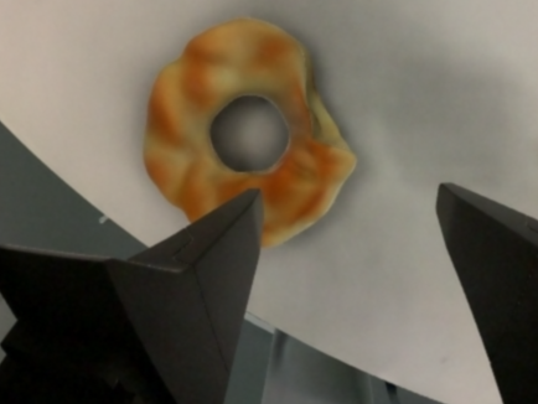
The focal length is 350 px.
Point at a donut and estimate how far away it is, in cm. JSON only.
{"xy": [231, 45], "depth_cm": 13.4}
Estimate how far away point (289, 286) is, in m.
0.191
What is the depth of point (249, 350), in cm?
113.2
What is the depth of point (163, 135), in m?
0.145
